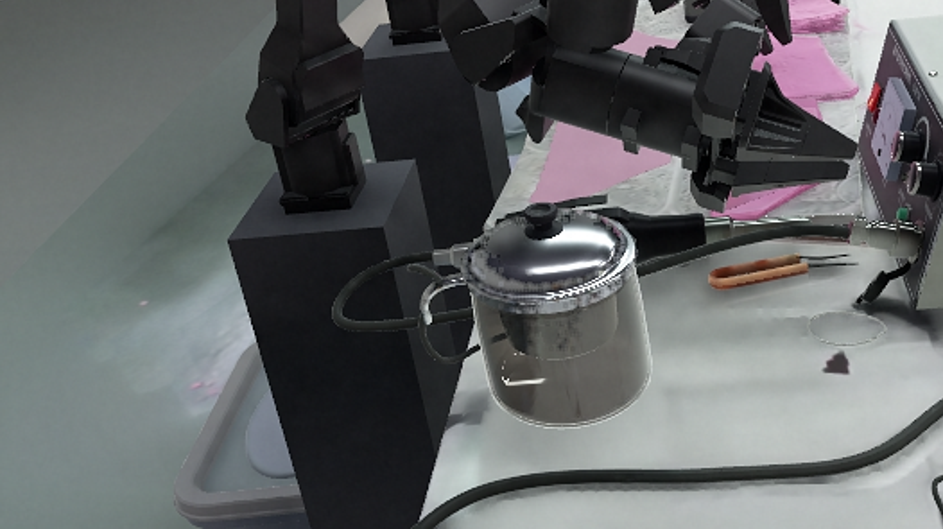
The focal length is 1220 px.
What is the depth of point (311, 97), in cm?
101.2
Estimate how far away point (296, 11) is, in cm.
98.1
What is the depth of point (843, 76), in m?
1.15
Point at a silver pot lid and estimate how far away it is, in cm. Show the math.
Location: (569, 244)
Endpoints: (464, 253), (636, 253)
Apparent size = 636 - 464 = 172 px
Real size ≈ 10.8 cm
Distance = focal length × real size / apparent size = 1220 × 10.8 / 172 = 76.6 cm
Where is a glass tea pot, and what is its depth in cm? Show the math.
Location: (574, 375)
Endpoints: (484, 362), (648, 337)
Apparent size = √((648 - 484)² + (362 - 337)²) = 166 px
Real size ≈ 10.2 cm
Distance = focal length × real size / apparent size = 1220 × 10.2 / 166 = 75.0 cm
